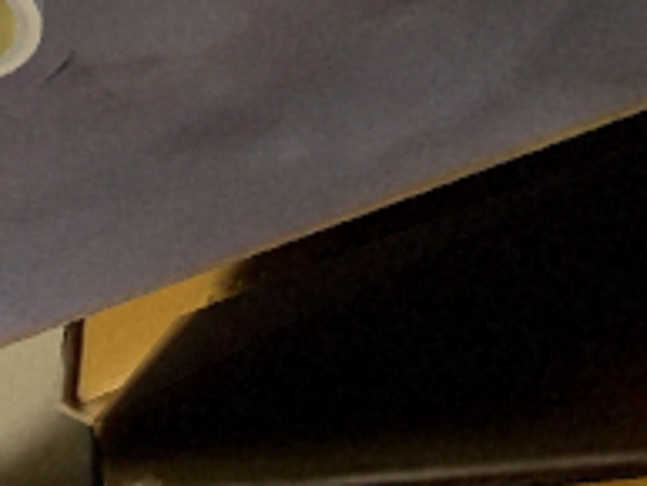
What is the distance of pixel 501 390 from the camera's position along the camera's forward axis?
0.621 metres

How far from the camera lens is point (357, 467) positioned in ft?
2.117

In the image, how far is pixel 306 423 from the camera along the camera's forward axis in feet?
2.174

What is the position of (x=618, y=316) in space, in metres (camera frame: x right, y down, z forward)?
(0.104, 0.026, 0.628)

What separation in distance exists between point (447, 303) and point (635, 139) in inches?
5.09

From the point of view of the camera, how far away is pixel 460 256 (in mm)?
708

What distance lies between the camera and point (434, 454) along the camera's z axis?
62.8 cm

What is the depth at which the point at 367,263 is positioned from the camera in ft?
2.489

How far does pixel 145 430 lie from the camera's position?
2.320 feet

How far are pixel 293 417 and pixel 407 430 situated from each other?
5.1 cm

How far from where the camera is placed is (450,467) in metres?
0.622

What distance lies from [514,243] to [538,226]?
0.039ft

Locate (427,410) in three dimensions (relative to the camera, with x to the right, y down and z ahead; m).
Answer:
(0.037, 0.060, 0.634)

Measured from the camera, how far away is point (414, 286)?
70.5cm

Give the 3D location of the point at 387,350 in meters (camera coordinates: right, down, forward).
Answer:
(0.024, 0.041, 0.674)
